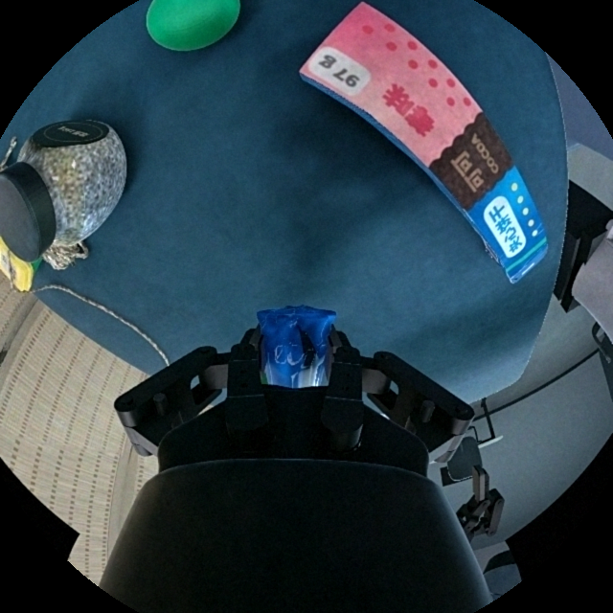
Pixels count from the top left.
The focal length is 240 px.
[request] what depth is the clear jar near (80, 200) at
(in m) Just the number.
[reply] 0.088
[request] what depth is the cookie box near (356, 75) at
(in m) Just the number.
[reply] 0.071
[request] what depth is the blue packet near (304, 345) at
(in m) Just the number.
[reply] 0.128
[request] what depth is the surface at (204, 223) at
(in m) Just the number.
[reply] 0.179
